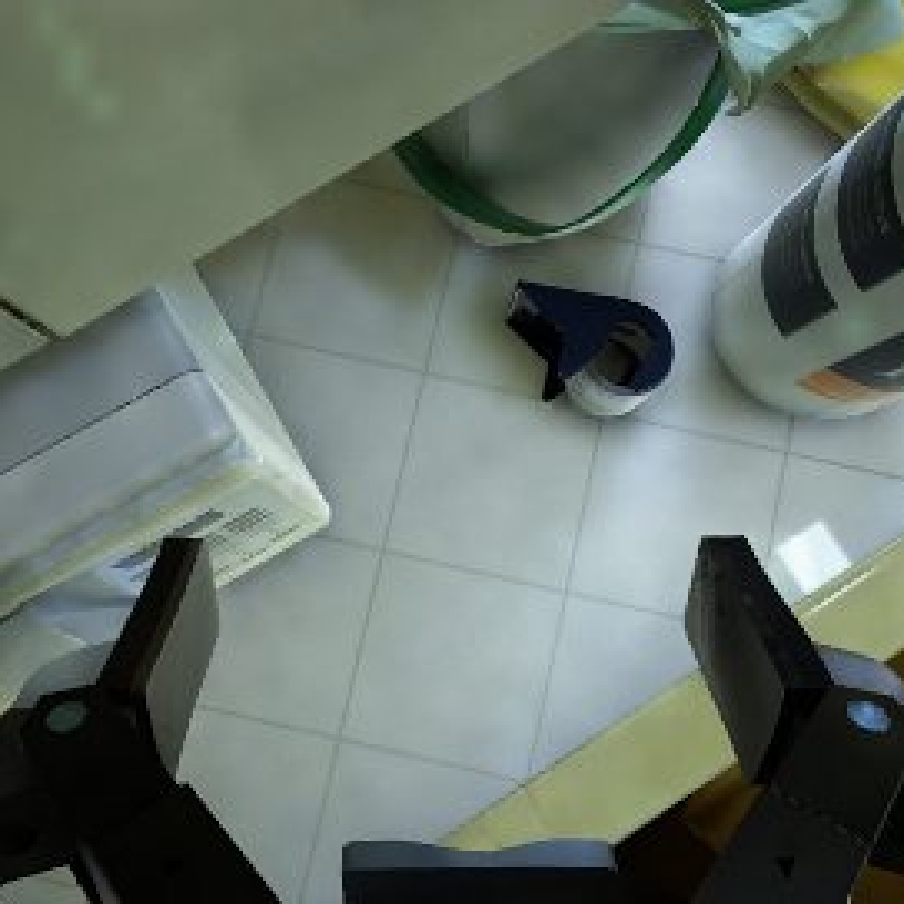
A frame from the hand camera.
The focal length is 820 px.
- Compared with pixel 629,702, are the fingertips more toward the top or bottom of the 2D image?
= Top.
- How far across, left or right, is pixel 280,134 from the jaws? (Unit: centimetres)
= left by 2.7
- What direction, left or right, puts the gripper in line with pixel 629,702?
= right
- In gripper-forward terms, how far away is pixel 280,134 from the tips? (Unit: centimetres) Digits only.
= 0.6
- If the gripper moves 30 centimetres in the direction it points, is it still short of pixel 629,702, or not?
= No.
